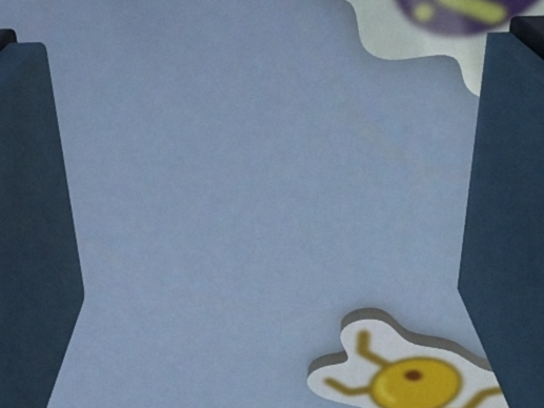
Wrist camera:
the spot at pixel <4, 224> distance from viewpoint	5.3 cm.
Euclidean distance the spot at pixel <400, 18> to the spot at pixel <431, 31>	0.5 cm.
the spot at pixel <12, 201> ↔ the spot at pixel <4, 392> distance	1.4 cm.
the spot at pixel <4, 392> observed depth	5.3 cm.
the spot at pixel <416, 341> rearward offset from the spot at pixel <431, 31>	4.5 cm.
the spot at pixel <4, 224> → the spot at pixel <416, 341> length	11.9 cm.
